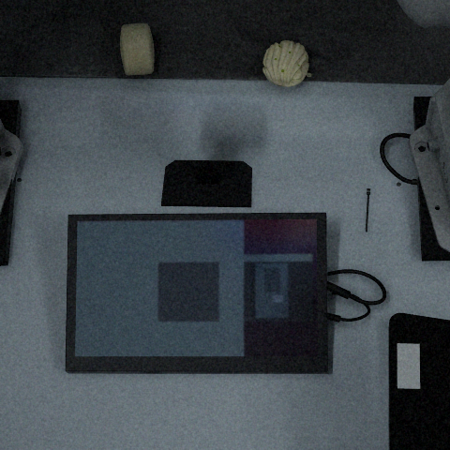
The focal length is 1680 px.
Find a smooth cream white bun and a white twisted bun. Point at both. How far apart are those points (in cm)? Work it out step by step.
Smooth cream white bun: pixel (133, 33), depth ≈ 193.6 cm
White twisted bun: pixel (292, 68), depth ≈ 192.7 cm
Offset in the image plane ≈ 18.7 cm
Depth offset = 193.6 − 192.7 = 0.9 cm
Total distance = √(offset in the image plane² + depth offset²) = √(18.7² + 0.9²) = 18.7 cm
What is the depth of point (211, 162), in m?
1.887
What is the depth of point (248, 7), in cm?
200.6
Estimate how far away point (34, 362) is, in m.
1.761
